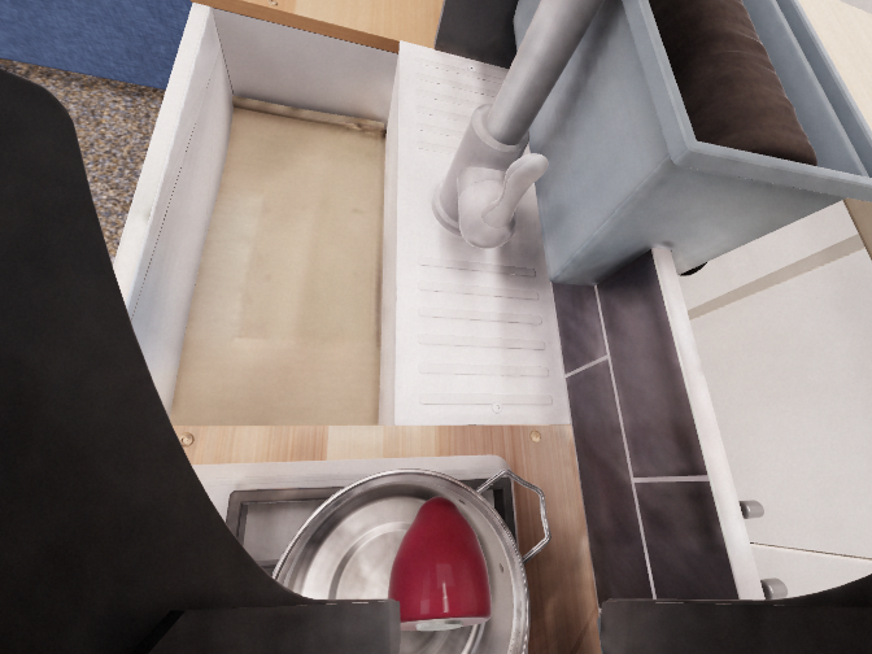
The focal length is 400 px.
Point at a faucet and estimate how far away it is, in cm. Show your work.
Location: (558, 38)
Endpoints: (529, 26), (573, 51)
Span in pixels = sqrt((573 - 529)^2 + (51 - 26)^2) = 51 px
Real span ≈ 2.3 cm
Depth = focal length * real span / span in pixels = 400 * 2.3 / 51 = 18.0 cm
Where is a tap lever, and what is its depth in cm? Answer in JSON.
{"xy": [496, 221], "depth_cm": 22.5}
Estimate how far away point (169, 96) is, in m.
0.27
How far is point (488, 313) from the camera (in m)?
0.27
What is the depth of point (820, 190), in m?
0.14
